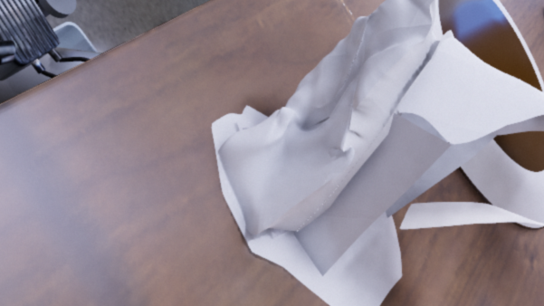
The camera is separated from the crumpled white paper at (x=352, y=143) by 0.450 metres.
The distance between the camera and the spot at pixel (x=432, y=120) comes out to 0.456 metres.
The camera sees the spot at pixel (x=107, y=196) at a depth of 0.389 metres.
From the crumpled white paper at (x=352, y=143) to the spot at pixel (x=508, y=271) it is 0.270 metres.
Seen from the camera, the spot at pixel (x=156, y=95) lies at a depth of 0.439 metres.
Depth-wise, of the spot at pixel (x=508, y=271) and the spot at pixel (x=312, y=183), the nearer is the spot at pixel (x=312, y=183).
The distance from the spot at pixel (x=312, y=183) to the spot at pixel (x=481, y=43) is 0.354 metres.
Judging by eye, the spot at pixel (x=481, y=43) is 0.751 metres from the camera.
